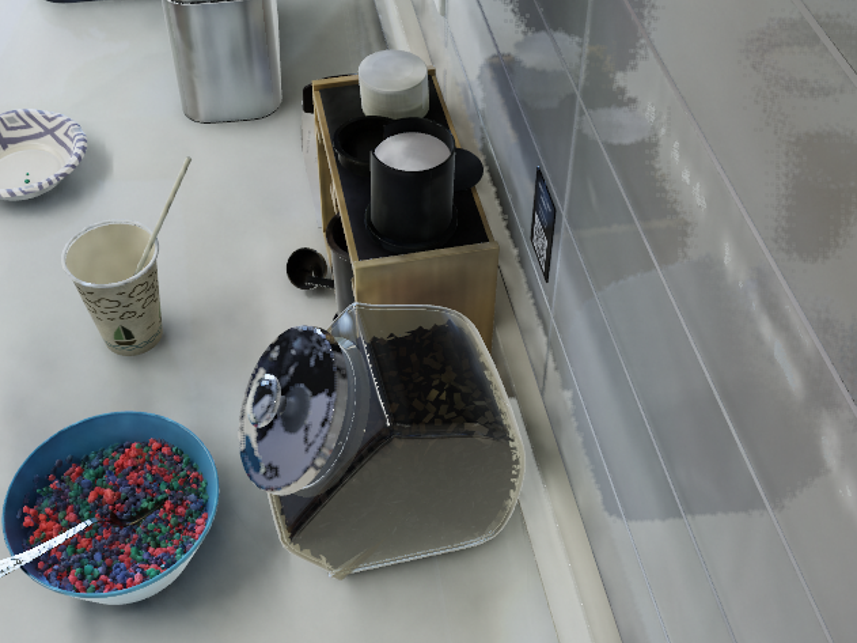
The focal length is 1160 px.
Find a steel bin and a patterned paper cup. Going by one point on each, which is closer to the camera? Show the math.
Steel bin: pixel (220, 11), depth: about 126.2 cm
Patterned paper cup: pixel (113, 311), depth: about 106.9 cm
Compare the depths: 106.9 < 126.2
Answer: patterned paper cup
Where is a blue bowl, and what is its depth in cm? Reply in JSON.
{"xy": [60, 447], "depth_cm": 98.9}
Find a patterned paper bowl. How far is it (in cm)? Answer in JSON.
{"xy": [33, 144], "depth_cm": 135.3}
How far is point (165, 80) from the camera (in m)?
1.435
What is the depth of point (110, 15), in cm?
154.1
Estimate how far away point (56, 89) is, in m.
1.433
